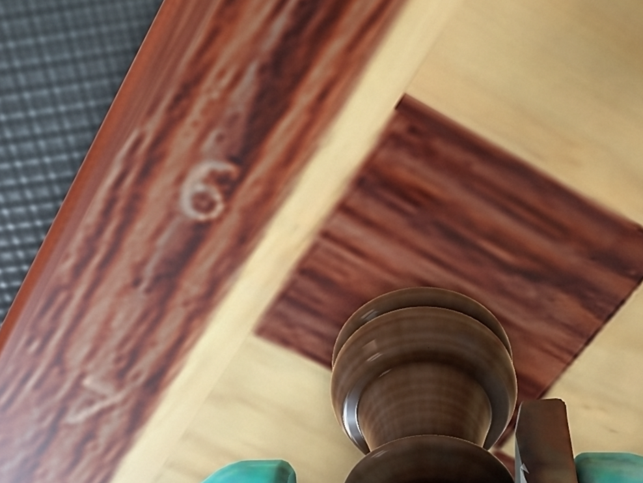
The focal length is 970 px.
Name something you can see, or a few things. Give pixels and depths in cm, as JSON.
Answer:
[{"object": "dark brown pawn", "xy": [422, 411], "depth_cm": 7.2}]

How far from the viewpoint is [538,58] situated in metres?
0.085

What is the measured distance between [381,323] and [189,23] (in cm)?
3.2

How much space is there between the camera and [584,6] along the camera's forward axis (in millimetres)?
83

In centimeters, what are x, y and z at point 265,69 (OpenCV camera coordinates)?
(-0.5, -1.5, 8.7)

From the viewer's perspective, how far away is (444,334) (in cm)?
7.5

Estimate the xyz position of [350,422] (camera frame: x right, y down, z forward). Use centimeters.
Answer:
(0.2, 1.5, 7.8)

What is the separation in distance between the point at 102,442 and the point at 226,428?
14 mm

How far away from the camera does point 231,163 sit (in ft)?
0.303

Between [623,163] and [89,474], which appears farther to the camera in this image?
[89,474]

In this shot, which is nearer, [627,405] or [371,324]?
[371,324]

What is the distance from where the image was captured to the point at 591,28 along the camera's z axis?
0.084 m

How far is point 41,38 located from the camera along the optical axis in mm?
115

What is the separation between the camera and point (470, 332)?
0.248ft

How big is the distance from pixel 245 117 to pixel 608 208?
1.40 inches

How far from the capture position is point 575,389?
103mm

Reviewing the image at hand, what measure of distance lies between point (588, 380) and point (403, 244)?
2.6 cm
